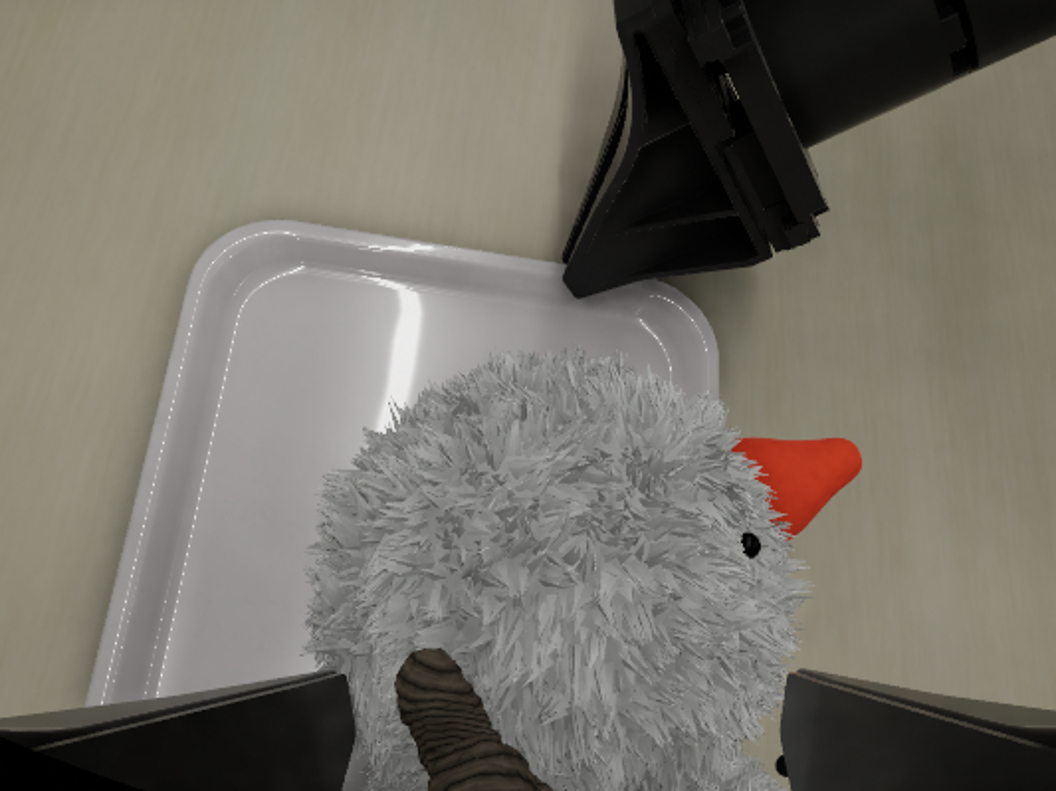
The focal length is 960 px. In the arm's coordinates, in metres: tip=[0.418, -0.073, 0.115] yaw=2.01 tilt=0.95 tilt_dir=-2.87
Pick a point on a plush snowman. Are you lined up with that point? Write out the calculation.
Plush snowman: at (627, 530)
Spot straight below the gripper: (510, 726)
Error right in the picture ≈ 0.019 m
Error up in the picture ≈ 0.033 m
Picture right, in the arm's axes = (cos(yaw), sin(yaw)) = (cos(2.01), sin(2.01)) = (-0.425, 0.905)
Picture up, in the arm's axes = (-sin(yaw), cos(yaw)) = (-0.905, -0.425)
Move = error right × picture right + error up × picture up = 0.019 × (-0.425, 0.905) + 0.033 × (-0.905, -0.425) = (-0.038, 0.003) m
New position = tip + move = (0.418, -0.073) + (-0.038, 0.003) = (0.380, -0.070) m
Length of the move = √((-0.038)² + 0.003²) = 0.038 m
Lined up (within 0.02 m)? 0.038 ≥ 0.02, so no
